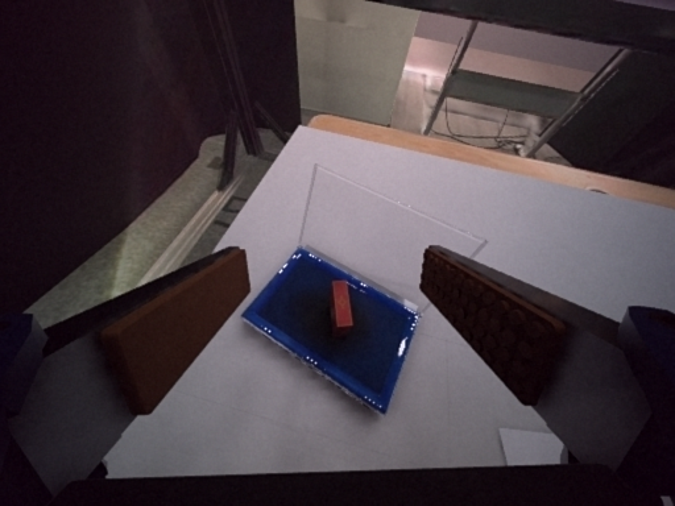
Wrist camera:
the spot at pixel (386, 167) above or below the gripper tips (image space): Above
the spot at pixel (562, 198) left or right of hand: Right
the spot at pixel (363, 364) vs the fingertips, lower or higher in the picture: Lower
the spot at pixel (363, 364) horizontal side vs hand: Right
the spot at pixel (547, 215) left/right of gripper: Right
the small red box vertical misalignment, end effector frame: Down 3.8 centimetres
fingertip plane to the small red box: 2.7 centimetres
